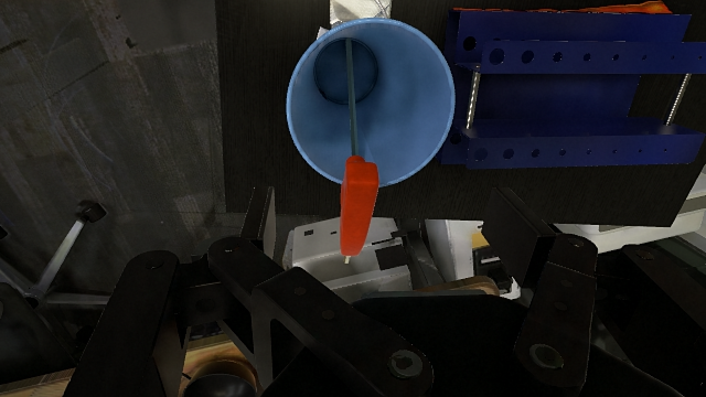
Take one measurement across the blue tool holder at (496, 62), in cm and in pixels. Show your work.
True size ~ 12.0 cm
Edge pixels: (567, 10), (572, 166)
Size in pixels = sqrt((572 - 567)**2 + (166 - 10)**2) = 156 px
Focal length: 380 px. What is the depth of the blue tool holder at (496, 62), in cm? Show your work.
Distance from the camera = focal length * true size / size in pixels = 380 * 12.0 / 156 = 29.2 cm
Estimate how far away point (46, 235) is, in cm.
138.2
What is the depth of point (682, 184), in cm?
41.0
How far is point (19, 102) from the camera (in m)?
1.173
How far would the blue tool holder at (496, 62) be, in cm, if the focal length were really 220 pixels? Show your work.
Distance from the camera = focal length * true size / size in pixels = 220 * 12.0 / 156 = 16.9 cm
